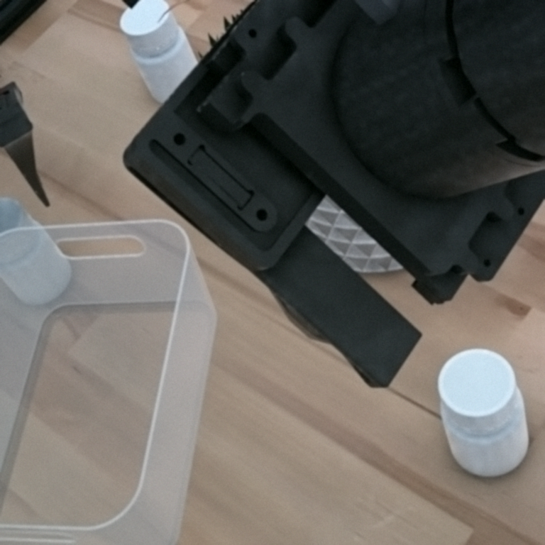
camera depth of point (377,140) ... 25.7 cm
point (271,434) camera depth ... 60.0 cm
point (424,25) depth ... 22.8 cm
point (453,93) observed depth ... 22.5 cm
